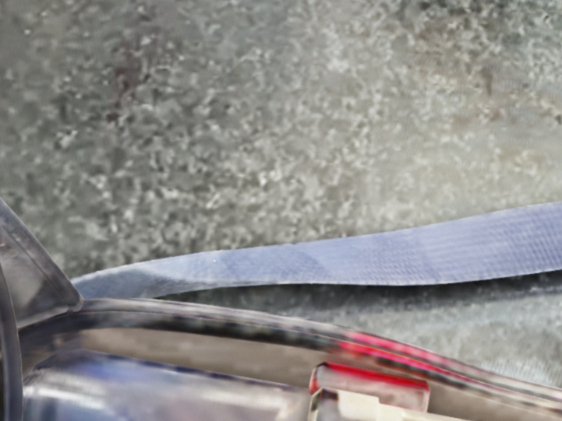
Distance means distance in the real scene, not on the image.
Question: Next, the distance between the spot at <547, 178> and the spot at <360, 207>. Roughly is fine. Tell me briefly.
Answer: It comes to 5 cm.

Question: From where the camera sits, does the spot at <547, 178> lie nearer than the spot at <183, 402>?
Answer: Nope

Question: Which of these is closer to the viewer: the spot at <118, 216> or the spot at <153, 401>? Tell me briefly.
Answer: Should be the spot at <153, 401>.

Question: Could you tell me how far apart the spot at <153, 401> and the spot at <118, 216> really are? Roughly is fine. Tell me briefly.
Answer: Roughly 12 cm in a straight line.

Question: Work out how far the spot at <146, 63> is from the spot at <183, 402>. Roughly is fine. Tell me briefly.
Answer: About 17 cm, straight-line.

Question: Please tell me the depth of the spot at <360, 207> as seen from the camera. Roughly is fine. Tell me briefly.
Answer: Looks like 54 cm.

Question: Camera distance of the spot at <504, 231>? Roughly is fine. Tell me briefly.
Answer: Roughly 52 cm.

